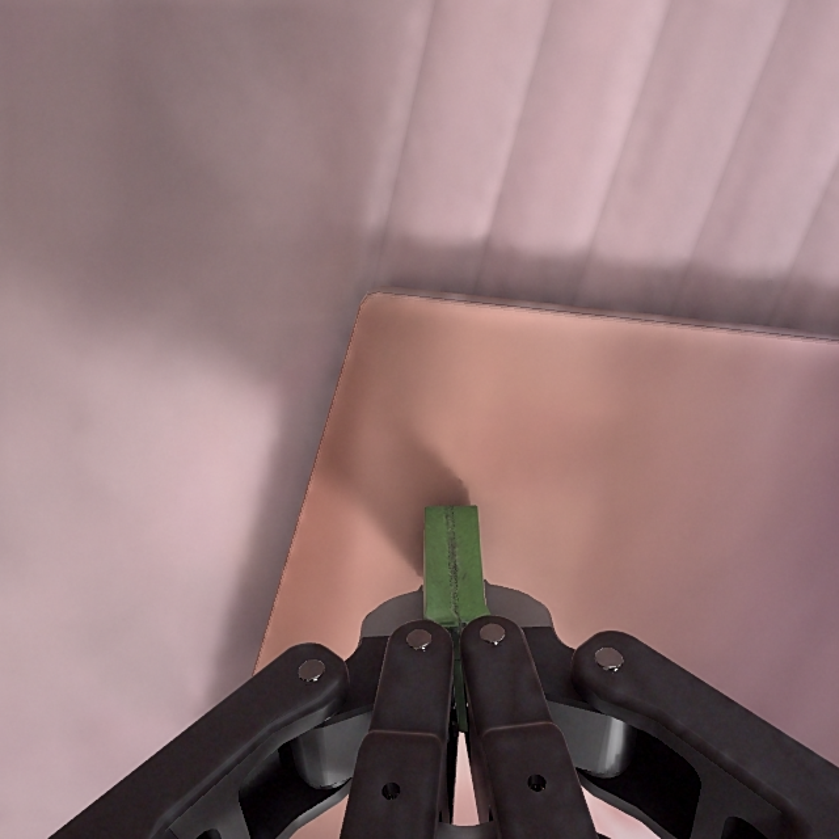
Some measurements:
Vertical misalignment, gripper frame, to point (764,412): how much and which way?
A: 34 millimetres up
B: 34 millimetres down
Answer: A: 34 millimetres up
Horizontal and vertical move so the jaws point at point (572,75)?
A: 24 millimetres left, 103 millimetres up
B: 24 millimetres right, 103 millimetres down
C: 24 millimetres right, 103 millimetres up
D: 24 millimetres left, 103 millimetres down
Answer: C: 24 millimetres right, 103 millimetres up
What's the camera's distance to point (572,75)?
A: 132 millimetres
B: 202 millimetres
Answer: A: 132 millimetres
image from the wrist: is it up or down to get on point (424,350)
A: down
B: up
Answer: B: up
